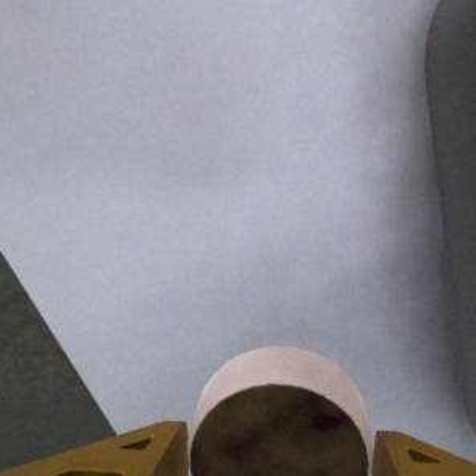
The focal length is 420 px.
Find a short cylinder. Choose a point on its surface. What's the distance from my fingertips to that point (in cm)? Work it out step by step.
Where the fingertips would meet: at (281, 440), depth ≈ 8.8 cm
Short cylinder: at (275, 434), depth ≈ 7.5 cm
Forward = object depth − fingertip depth = 7.5 − 8.8 = -1.3 cm
Right of the fingertips ≈ -0.1 cm
Down from the fingertips ≈ -0.7 cm
Straight-line distance = √(forward² + right² + down²) = √((-1.3)² + (-0.1)² + (-0.7)²) = 1.5 cm
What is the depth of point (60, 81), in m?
0.18
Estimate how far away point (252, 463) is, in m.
0.08
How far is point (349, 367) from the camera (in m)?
0.20
